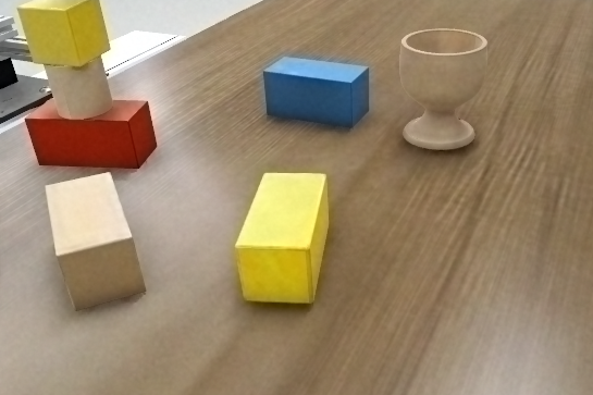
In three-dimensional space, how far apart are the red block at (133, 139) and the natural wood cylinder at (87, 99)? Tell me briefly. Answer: About 3 centimetres, straight-line.
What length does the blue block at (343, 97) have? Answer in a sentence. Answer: I'd guess 7 centimetres.
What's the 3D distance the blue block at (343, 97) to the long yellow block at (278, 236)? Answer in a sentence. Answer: The distance is about 17 centimetres.
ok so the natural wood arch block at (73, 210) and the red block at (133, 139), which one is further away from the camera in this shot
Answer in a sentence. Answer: The red block is farther.
